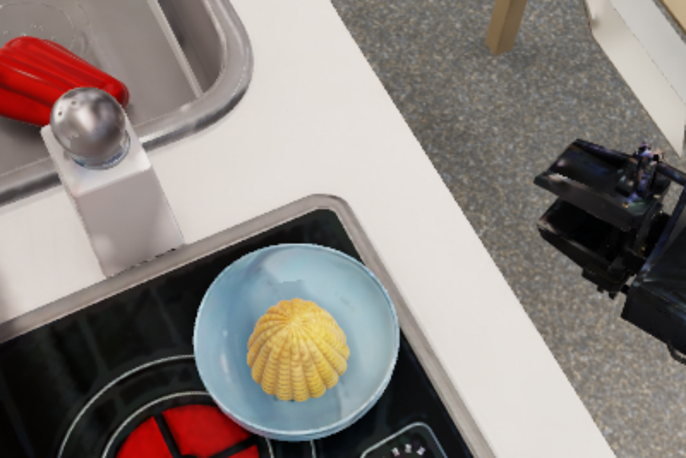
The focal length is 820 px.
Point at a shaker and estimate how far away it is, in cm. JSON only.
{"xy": [91, 127], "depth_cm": 28.0}
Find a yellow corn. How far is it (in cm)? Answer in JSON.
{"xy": [292, 364], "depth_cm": 30.4}
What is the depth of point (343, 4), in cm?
111.4
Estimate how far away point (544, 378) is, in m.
0.357
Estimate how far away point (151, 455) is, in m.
0.320
